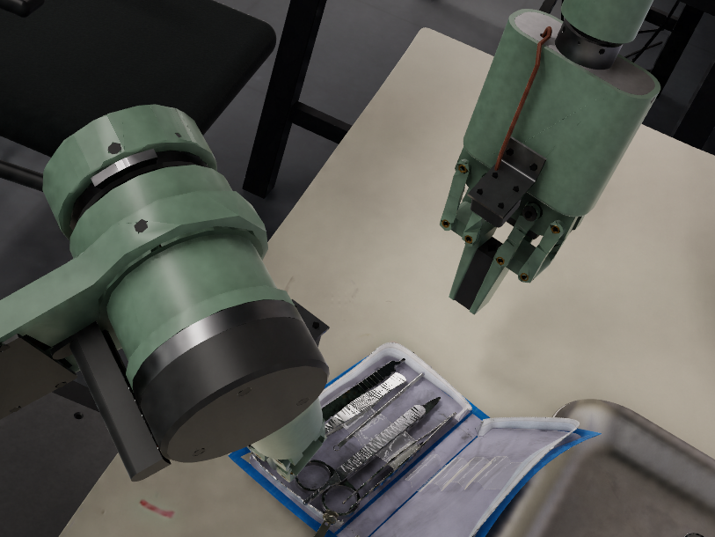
Between point column 616, row 204 and point column 363, row 101, what's closest to the camera?
[1] point column 363, row 101
[2] point column 616, row 204
Answer:
[2] point column 616, row 204
Which is nearest the camera out of point column 393, row 176 and point column 93, row 57?
[1] point column 93, row 57
[2] point column 393, row 176
Answer:
[2] point column 393, row 176
Who's farther from the camera here, point column 577, row 222 or point column 241, row 432?
[1] point column 577, row 222
[2] point column 241, row 432
Answer:
[1] point column 577, row 222
Where along the depth axis is point column 448, row 177, counting from the camera?
[1] 604 mm
[2] 966 mm
Answer:
[2] 966 mm
